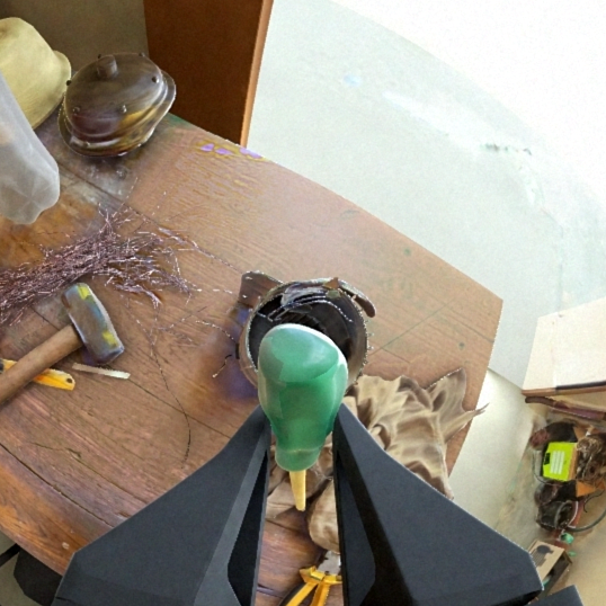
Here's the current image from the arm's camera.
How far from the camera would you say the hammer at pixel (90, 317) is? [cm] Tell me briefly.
35.8cm from the camera.
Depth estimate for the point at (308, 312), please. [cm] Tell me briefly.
Around 34.5cm.
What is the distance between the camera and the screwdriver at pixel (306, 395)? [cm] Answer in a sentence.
The depth is 6.7cm.
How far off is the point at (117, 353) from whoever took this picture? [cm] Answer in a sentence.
The camera is 37.2cm from the point at (117, 353).
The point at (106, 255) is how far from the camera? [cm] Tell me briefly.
Depth: 40.1cm.
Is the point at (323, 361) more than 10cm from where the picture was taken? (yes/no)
No.
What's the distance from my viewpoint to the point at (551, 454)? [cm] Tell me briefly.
133.4cm or so.
